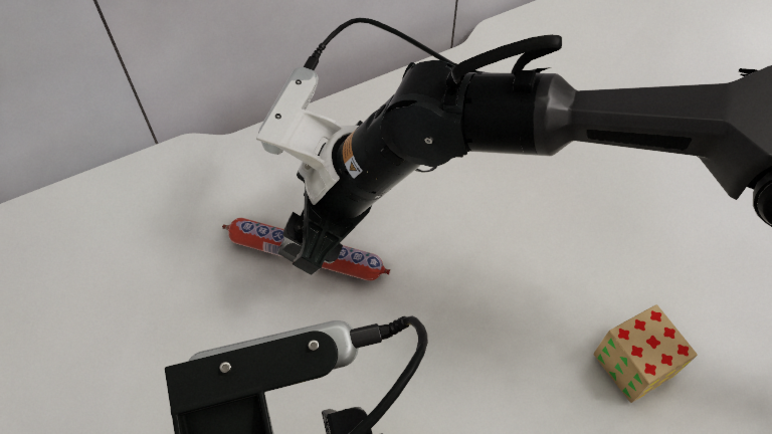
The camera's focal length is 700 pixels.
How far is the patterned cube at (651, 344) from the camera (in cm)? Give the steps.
Physical size ≈ 7.5 cm
Edge pixels: (611, 376), (675, 327)
Size in the image = √((675 − 611)² + (376 − 327)²) = 81 px
Distance from the camera = focal length × physical size ÷ size in the image = 700 × 7.5 ÷ 81 = 64.8 cm
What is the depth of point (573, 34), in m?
0.905
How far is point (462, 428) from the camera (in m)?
0.636
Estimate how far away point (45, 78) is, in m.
0.670
